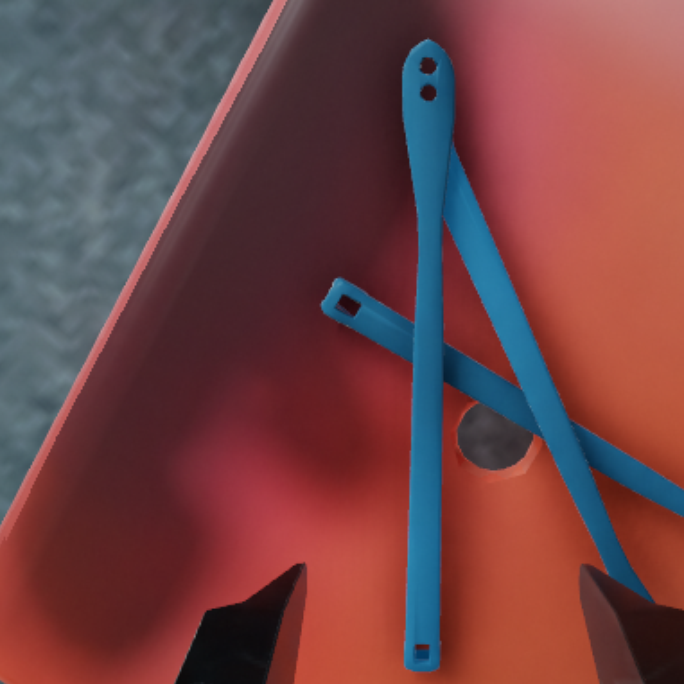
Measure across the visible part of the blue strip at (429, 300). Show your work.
Physical size ≈ 14.0 cm
Edge pixels: (429, 39), (429, 670)
Size in pixels = 670 - 39 = 631 px
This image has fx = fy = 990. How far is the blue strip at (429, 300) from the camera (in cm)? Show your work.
Distance from the camera = focal length · physical size / size in pixels = 990 · 14.0 / 631 = 22.0 cm
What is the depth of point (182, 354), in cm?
22.4
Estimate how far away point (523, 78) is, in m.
0.21
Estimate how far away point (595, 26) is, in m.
0.21
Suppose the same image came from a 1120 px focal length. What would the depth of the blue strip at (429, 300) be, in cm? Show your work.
Distance from the camera = focal length · physical size / size in pixels = 1120 · 14.0 / 631 = 24.8 cm
